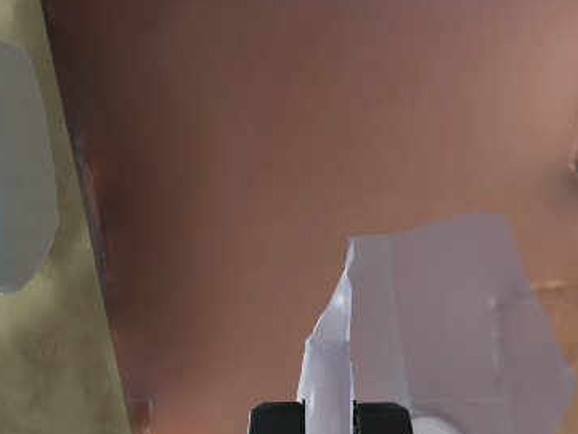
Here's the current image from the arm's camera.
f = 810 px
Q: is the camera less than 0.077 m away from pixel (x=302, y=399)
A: nope
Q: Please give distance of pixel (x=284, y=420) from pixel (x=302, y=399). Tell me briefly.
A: About 0.005 m, straight-line.
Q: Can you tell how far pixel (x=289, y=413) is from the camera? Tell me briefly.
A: Maybe 0.126 m.
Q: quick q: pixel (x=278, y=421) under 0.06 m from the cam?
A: nope
